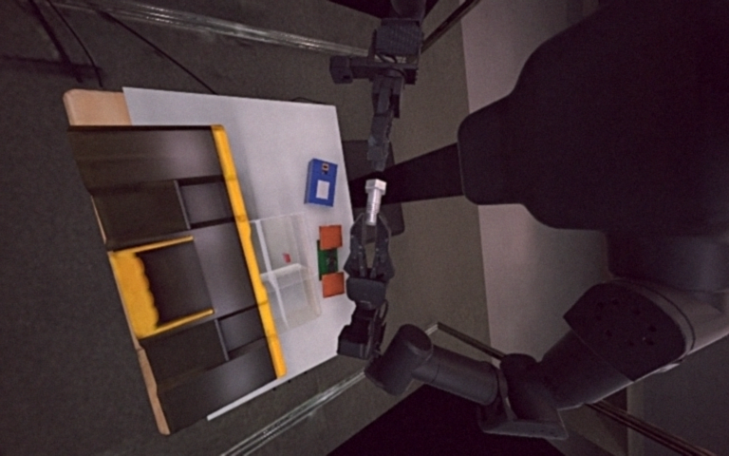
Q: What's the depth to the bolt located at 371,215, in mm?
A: About 390 mm from the camera.
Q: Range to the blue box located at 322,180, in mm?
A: The camera is 656 mm from the blue box located at 322,180.
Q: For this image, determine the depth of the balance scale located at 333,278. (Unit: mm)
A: Close to 694 mm.
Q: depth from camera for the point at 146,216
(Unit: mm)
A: Around 274 mm.
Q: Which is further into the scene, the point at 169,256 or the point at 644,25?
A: Farther: the point at 169,256
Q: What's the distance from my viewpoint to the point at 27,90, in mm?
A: Close to 794 mm.
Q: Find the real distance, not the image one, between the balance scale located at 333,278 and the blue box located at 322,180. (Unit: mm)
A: Around 299 mm, point to point.
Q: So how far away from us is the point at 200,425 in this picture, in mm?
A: Estimated at 1070 mm.
